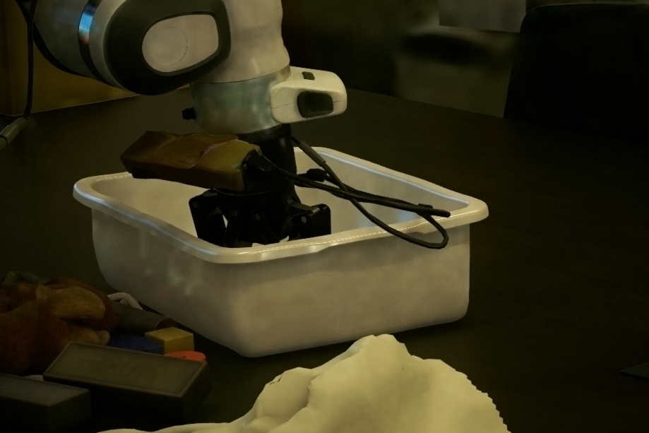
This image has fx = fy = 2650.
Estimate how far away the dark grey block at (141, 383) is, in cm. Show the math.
Physical span ≈ 13.3 cm
Endpoints: (46, 369), (208, 394)
Span in the image = sqrt((208 - 46)^2 + (394 - 369)^2) = 164 px
Distance from the camera = focal length * physical span / span in the image = 2650 * 13.3 / 164 = 214.9 cm
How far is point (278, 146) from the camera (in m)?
2.26
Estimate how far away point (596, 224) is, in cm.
269.1
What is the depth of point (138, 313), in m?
2.31
